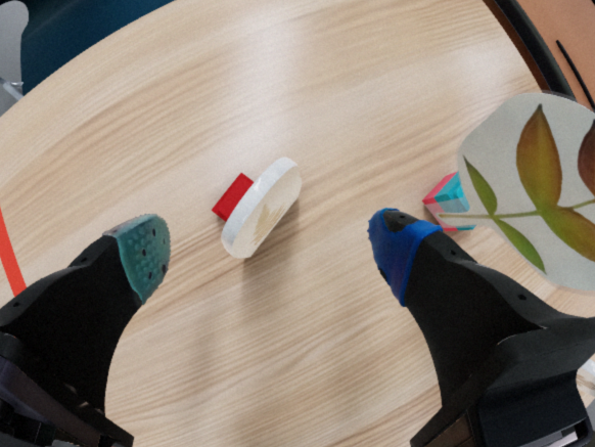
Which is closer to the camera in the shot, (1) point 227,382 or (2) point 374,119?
(1) point 227,382

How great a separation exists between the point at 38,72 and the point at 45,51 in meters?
0.06

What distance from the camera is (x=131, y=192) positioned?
22.0cm

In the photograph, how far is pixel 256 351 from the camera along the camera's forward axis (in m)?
0.22

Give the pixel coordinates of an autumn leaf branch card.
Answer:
(547, 145)

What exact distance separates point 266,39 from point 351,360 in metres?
0.26

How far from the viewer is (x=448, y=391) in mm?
80

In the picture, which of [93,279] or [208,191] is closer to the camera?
[93,279]

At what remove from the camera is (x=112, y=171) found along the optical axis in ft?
0.72

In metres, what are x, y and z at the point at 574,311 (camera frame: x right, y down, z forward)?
(0.299, 0.087, 0.252)

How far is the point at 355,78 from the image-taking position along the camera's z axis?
0.24 metres

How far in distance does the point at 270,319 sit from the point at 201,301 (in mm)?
51

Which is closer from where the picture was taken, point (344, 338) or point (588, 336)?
point (588, 336)

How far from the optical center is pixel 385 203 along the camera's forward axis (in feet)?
0.78

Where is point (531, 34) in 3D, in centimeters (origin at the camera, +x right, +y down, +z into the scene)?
(26.9, -22.1, 26.3)

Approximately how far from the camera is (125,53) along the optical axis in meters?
0.23

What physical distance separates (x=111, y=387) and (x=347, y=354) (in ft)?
0.63

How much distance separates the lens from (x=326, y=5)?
0.24 metres
